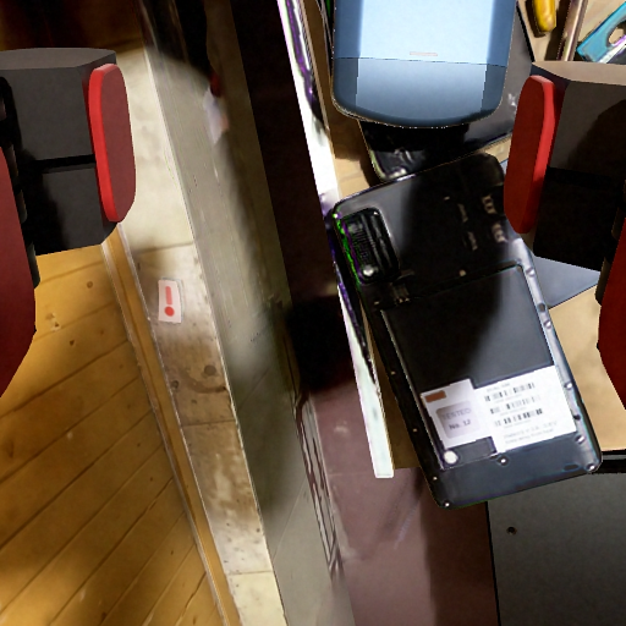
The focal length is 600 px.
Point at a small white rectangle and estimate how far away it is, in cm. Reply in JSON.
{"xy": [169, 308], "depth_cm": 66.6}
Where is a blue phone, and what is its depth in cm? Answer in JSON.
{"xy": [426, 83], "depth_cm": 19.7}
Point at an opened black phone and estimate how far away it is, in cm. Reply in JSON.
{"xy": [448, 334], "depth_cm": 24.6}
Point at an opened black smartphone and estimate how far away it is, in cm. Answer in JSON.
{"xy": [449, 210], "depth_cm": 23.5}
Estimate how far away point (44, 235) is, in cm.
13.0
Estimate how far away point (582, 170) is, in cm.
12.5
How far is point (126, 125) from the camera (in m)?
0.151
